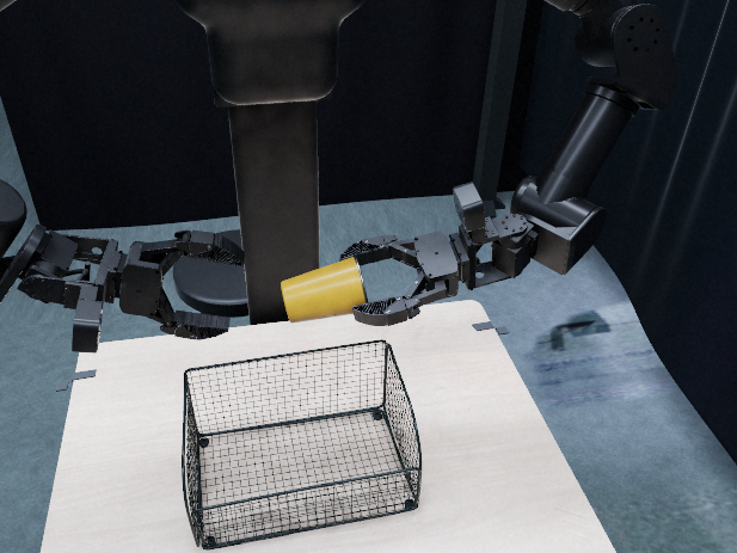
Input: The yellow metal cup at pixel [337, 299] vs the spot at [97, 134], which is nearer the lens?
Output: yellow metal cup at pixel [337, 299]
Input: What depth does the camera see the black wire basket at pixel [200, 538] at, in feet? Number only.
Output: 3.2
Input: How far back from the lens is the spot at [63, 110], in feet? Number only.
Output: 7.9
Input: Tell me how far it is between the yellow metal cup at pixel [337, 299] and the black wire basket at pixel [200, 538]. (Unit: feet) Number only.
Output: 1.3
Input: What is the distance between the camera and the spot at [252, 302], in feet? Number only.
Output: 4.4
Input: What's the range from the camera to the spot at [415, 149], in feet? Number only.
Output: 9.2
Input: In terms of distance from the camera, by what margin does the spot at [210, 276] exceed the spot at [259, 259], in feet? Number only.
Output: 1.6
